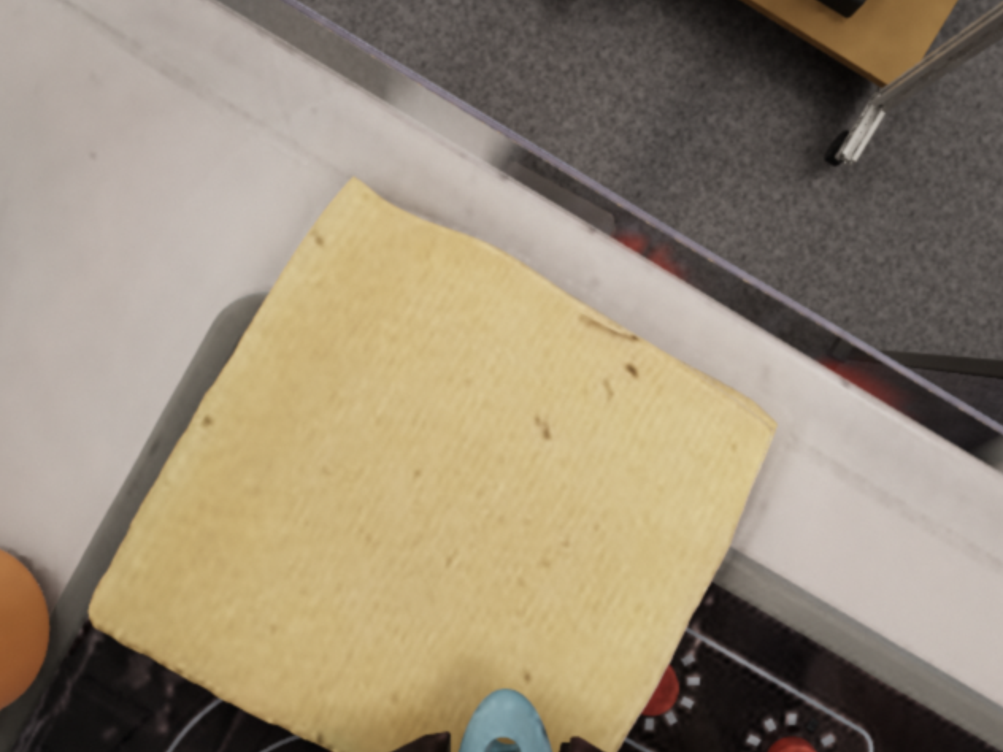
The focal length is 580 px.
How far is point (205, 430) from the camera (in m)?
0.11
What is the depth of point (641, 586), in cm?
11.9
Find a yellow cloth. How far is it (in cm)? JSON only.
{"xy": [507, 451], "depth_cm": 11.6}
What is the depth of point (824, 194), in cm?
75.9
